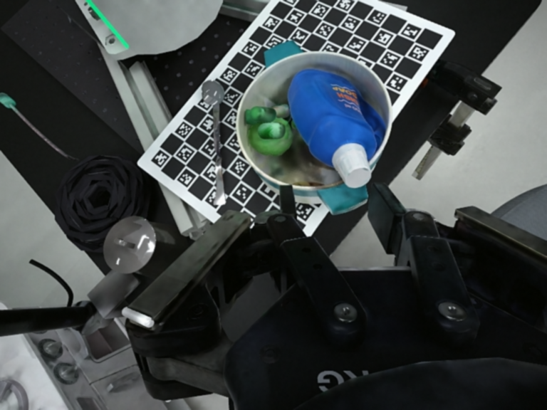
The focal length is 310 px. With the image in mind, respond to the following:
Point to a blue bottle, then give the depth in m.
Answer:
[332, 124], 0.219 m

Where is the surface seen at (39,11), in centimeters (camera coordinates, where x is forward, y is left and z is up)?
(51.3, 39.0, 32.2)

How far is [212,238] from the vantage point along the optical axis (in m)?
0.108

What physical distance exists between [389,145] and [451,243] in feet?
0.838

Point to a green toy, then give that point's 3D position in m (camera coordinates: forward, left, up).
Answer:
[263, 120], at (0.266, 0.008, 0.073)

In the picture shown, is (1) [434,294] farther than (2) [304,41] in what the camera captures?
No

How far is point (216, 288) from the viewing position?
0.345 feet

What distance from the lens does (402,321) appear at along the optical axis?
0.263 feet

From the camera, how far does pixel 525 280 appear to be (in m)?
0.099

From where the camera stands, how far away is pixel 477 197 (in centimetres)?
105.8

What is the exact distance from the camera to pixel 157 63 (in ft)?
1.417

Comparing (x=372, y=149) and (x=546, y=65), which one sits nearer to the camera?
(x=372, y=149)

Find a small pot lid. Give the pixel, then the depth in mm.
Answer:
[132,233], 298 mm

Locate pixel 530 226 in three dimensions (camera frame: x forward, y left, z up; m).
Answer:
(0.505, -0.421, -0.036)

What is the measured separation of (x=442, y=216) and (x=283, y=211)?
109.1 cm

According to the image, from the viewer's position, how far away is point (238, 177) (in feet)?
1.019

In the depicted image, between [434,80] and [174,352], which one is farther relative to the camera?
[434,80]

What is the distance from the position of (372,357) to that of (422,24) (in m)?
0.362

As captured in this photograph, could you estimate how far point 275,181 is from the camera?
23.8 cm

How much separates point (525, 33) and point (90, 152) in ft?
5.094

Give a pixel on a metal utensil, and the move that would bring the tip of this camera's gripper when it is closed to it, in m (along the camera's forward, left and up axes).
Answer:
(212, 89), offset (0.161, 0.098, 0.123)
